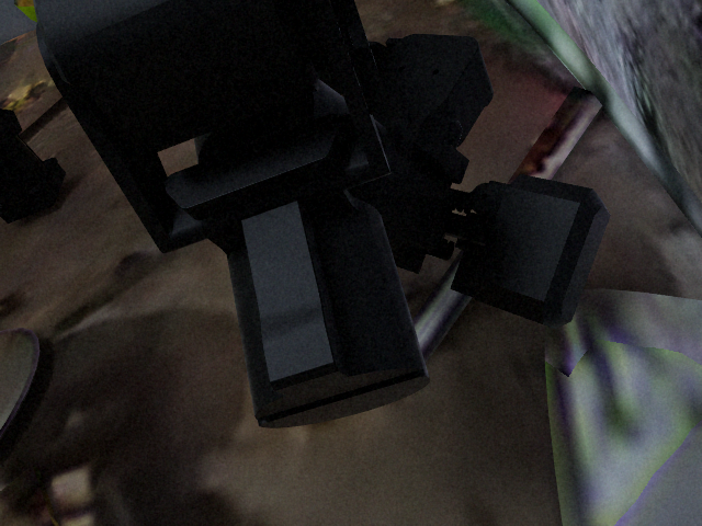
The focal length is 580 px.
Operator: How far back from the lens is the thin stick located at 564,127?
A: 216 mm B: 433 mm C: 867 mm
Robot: B
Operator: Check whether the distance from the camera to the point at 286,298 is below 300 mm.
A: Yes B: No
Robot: A
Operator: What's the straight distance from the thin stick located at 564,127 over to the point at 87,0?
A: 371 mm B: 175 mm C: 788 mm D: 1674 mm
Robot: A
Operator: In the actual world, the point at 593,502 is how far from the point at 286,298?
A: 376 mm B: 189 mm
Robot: B
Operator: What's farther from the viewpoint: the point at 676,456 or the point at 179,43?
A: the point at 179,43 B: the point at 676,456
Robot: B
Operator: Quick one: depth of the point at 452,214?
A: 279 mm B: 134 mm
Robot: A
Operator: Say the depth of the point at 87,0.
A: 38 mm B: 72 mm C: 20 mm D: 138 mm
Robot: D
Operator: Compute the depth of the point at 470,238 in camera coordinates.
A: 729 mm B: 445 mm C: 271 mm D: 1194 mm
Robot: C
